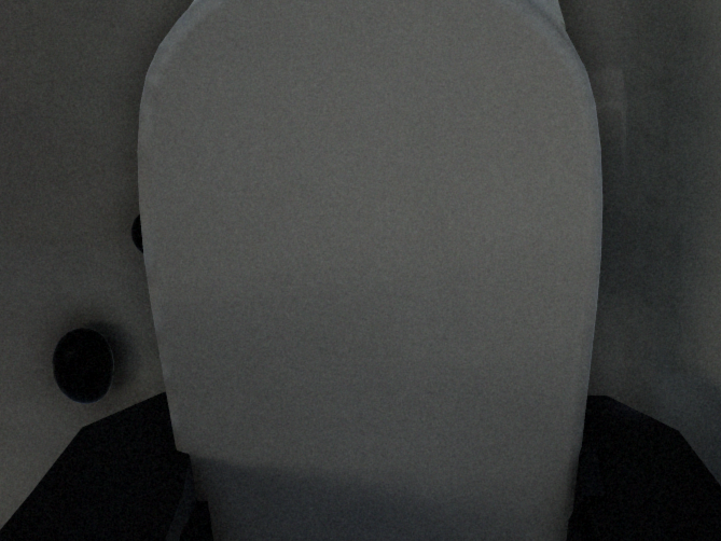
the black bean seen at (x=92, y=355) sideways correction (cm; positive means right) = -3.3
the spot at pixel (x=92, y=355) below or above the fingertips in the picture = above
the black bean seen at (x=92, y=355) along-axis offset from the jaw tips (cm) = 1.7
